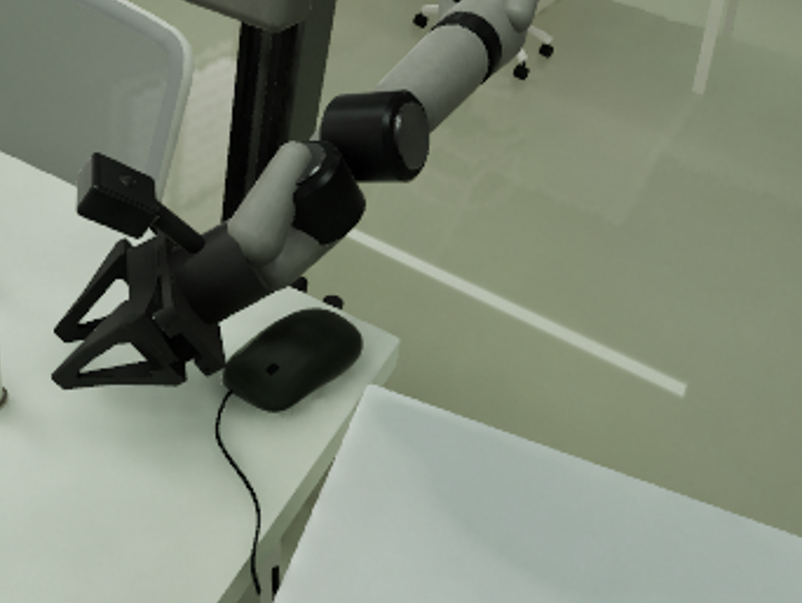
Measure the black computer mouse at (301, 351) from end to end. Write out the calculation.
Actual size: about 10.4 cm
Edges: (236, 396), (348, 321)
Size in pixels = sqrt((348 - 236)^2 + (396 - 321)^2) = 135 px
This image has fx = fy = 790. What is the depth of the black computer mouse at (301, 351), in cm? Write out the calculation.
Depth = focal length * actual size / size in pixels = 790 * 10.4 / 135 = 60.9 cm
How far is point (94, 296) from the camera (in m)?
0.53
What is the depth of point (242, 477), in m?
0.52
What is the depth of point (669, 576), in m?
0.32
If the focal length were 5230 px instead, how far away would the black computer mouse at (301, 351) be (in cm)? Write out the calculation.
Depth = focal length * actual size / size in pixels = 5230 * 10.4 / 135 = 402.9 cm
